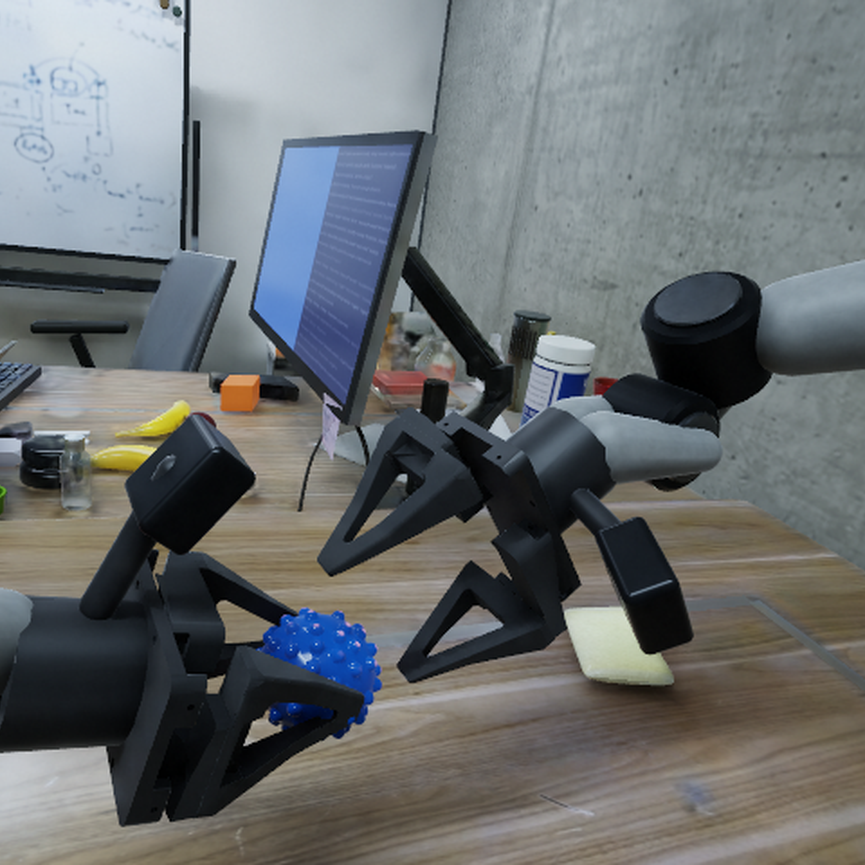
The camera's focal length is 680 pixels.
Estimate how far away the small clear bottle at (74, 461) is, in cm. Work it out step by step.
Real size ~ 9.6 cm
Edges: (73, 434), (77, 509)
Apparent size = sqrt((77 - 73)**2 + (509 - 434)**2) = 75 px
Depth = focal length * real size / apparent size = 680 * 9.6 / 75 = 87.0 cm
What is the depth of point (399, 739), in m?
0.52
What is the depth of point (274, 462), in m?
1.08
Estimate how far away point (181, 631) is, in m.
0.27
